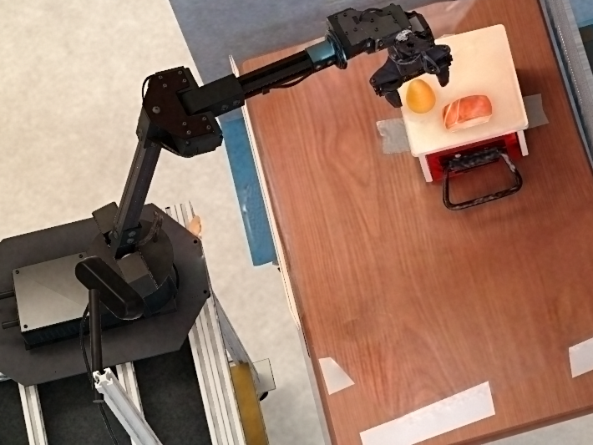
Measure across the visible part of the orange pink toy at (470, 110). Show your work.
Actual size ≈ 6.0 cm
Opposite edges: (442, 119), (491, 105)
Size in pixels = sqrt((491 - 442)^2 + (119 - 105)^2) = 51 px
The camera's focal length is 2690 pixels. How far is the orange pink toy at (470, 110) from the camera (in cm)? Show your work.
Depth = focal length * actual size / size in pixels = 2690 * 6.0 / 51 = 316.5 cm
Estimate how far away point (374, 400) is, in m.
3.19
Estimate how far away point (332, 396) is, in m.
3.20
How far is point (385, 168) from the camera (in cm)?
332.3
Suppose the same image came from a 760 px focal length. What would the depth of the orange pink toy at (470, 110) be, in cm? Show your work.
Depth = focal length * actual size / size in pixels = 760 * 6.0 / 51 = 89.4 cm
